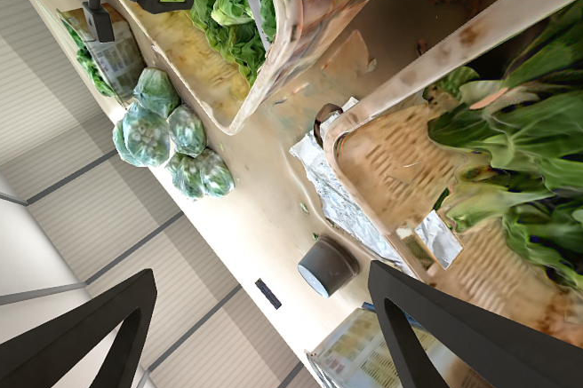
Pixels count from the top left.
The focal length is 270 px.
| gripper-frame offset to point column 286, row 7 | 31 millimeters right; 146 millimeters up; 258 millimeters forward. |
| point column 413, row 216 lateral offset from jaws | 229 millimeters right. |
| end-effector offset to point column 550, row 135 | 354 millimeters right; 8 millimeters up; 226 millimeters forward. |
